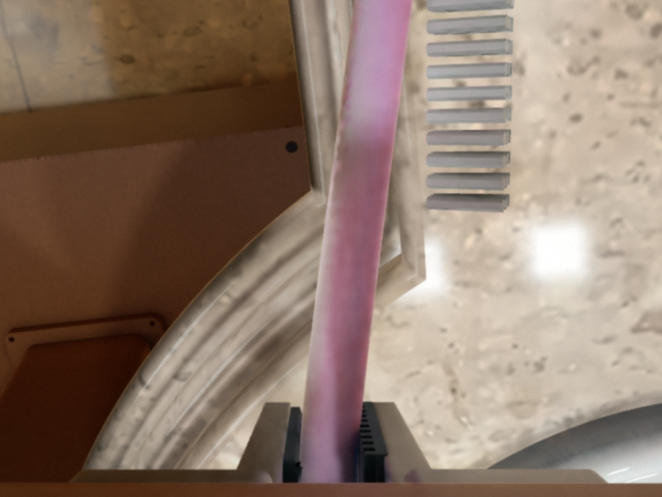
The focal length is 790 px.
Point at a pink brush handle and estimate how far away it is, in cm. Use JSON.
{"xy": [360, 192], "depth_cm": 15.0}
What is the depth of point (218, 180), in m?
0.82
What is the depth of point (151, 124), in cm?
87.4
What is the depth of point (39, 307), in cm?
88.1
